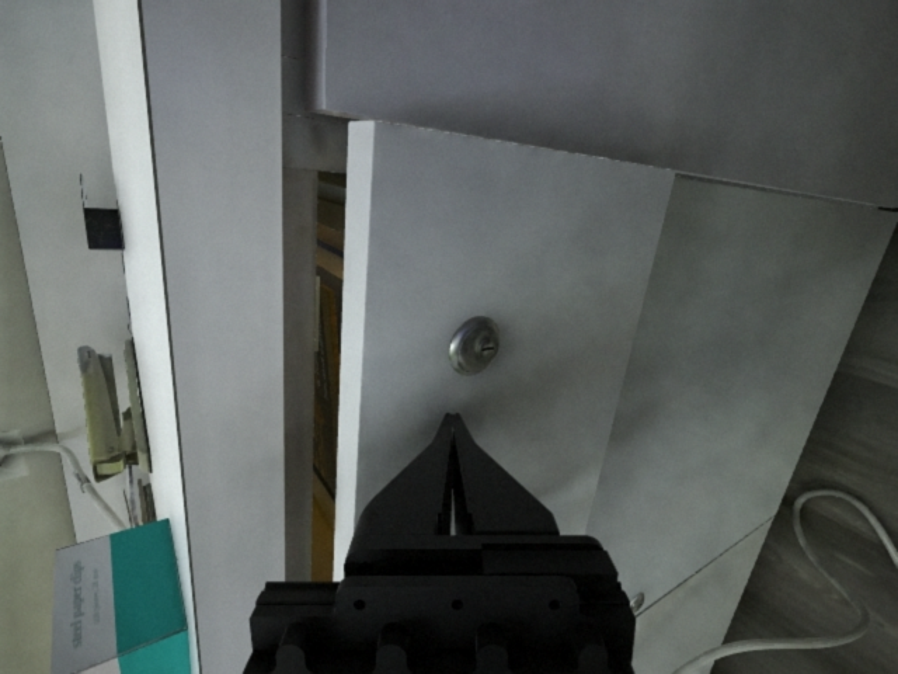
[request] In tool terms, how much left/right and up/down until the tool tip points at the spot at pixel (319, 562), in inches? Leave out the unit. Use signs: + is right and down.
[reply] (-5.2, 9.8)
[request] what correction lines the end effector up with the spot at pixel (473, 431)? horizontal and vertical
Answer in inches. Leave out the unit. Count right and down as positive.
[reply] (0.4, 0.3)
[request] pointing at the spot at pixel (533, 103): required horizontal and vertical move
Answer in inches. Leave out the unit. Use signs: + is right and down.
[reply] (1.4, -5.2)
[request] how far in front of the tool tip is the spot at pixel (533, 103), along the approach
Answer in inches. Leave out the unit.
[reply] 2.0
[request] Checking: how far is the spot at pixel (319, 562) from my camera right now, in inches? Leave out the unit.
[reply] 19.0
